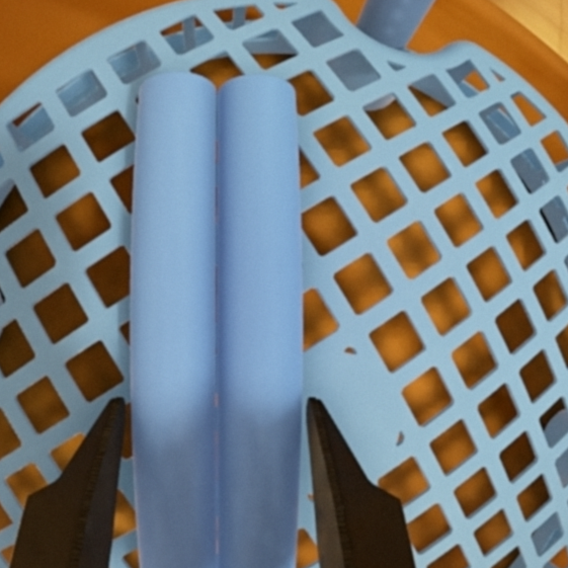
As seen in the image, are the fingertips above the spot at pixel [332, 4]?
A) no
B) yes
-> A
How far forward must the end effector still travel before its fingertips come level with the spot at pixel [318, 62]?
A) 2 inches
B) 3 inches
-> B
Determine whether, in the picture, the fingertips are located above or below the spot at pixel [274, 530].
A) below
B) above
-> B
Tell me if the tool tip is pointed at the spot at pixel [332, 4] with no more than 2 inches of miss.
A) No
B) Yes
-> A
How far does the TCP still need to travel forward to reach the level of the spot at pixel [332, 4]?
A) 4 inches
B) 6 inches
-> A
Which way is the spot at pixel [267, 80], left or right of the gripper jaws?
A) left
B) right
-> B
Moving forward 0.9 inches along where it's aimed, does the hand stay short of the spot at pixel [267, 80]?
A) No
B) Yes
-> B
